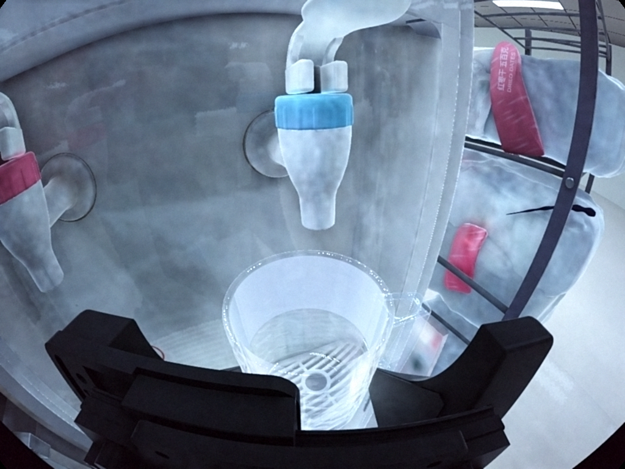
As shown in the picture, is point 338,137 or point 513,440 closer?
point 338,137

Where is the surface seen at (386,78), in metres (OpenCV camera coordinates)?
(0.037, -0.079, 0.115)

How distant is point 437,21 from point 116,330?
15.1cm

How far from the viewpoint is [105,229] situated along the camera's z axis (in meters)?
0.099

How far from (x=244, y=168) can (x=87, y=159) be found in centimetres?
7.4

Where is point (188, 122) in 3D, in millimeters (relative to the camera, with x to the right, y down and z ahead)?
(-52, -47, 96)

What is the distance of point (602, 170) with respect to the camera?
0.166 m

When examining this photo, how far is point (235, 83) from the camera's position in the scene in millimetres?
96

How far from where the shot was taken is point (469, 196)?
333 mm

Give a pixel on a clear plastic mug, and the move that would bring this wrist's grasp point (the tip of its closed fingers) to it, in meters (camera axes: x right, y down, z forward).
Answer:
(300, 332), offset (-0.004, -0.024, 0.008)

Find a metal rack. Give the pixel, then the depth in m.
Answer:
(581, 152), 0.142 m

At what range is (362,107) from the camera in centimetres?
12.5

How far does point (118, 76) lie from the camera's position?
0.239ft

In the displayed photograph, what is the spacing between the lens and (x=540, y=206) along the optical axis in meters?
0.244

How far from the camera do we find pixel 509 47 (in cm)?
19.8

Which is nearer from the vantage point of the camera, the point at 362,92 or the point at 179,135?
the point at 179,135

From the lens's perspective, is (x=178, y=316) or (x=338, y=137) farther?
(x=178, y=316)

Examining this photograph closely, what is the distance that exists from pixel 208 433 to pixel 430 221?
13.7 cm

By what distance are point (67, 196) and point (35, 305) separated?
0.081 m
